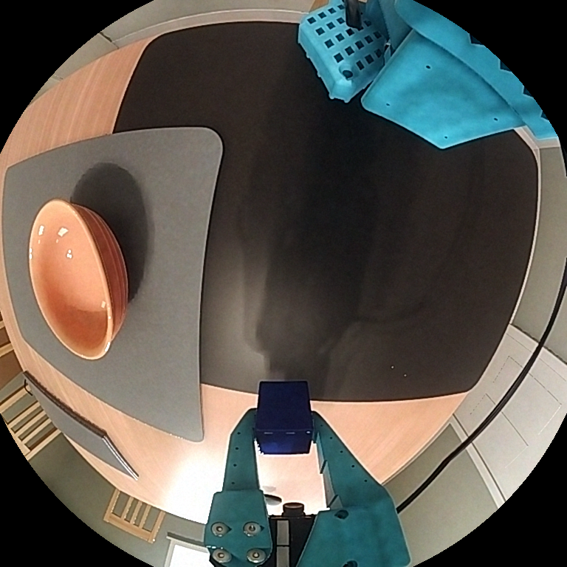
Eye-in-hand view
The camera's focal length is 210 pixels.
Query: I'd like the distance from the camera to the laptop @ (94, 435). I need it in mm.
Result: The range from the camera to the laptop @ (94, 435) is 201 mm.
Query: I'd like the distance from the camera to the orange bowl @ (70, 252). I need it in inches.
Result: The distance from the camera to the orange bowl @ (70, 252) is 4.2 in.
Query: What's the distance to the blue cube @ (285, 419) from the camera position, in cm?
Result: Along the camera's viewing axis, the blue cube @ (285, 419) is 9.1 cm out.
